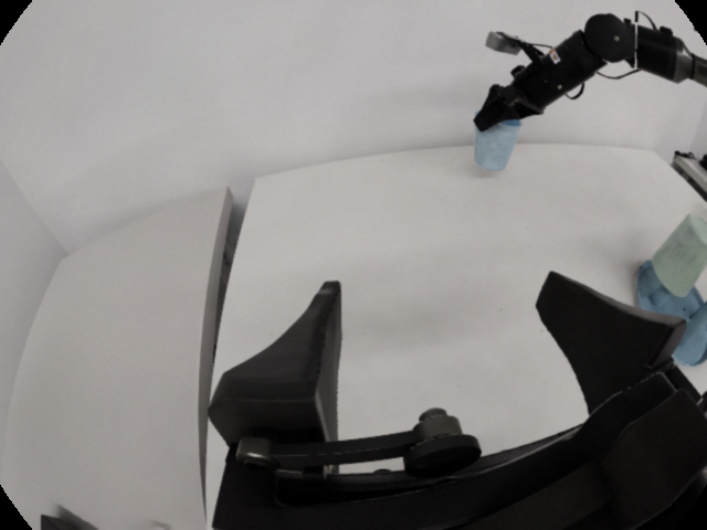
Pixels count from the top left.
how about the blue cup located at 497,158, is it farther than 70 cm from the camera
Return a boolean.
False

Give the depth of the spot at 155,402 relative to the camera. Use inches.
Approx. 10.3 in

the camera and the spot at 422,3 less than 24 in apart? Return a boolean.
True

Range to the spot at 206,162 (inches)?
Approx. 19.5 in

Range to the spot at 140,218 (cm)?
Approx. 56.3 cm

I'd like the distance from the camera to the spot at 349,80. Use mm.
Approx. 416 mm

